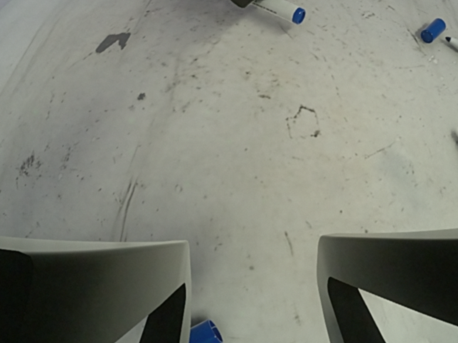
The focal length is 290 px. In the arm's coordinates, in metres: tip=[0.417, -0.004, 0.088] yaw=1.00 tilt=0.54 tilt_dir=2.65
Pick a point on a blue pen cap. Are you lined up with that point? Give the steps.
Blue pen cap: at (435, 26)
Spot straight below the gripper: (255, 269)
Error right in the image ~ 0.165 m
Error up in the image ~ 0.176 m
Image right, in the arm's axes = (cos(yaw), sin(yaw)) = (cos(1.00), sin(1.00)) = (0.540, 0.841)
Image up, in the arm's axes = (-sin(yaw), cos(yaw)) = (-0.841, 0.540)
Move = error right * image right + error up * image up = 0.165 * (0.540, 0.841) + 0.176 * (-0.841, 0.540) = (-0.059, 0.234) m
New position = tip + move = (0.417, -0.004) + (-0.059, 0.234) = (0.358, 0.230) m
Distance to move = sqrt((-0.059)**2 + 0.234**2) = 0.241 m
Lined up (within 0.02 m)? 0.241 >= 0.02, so no
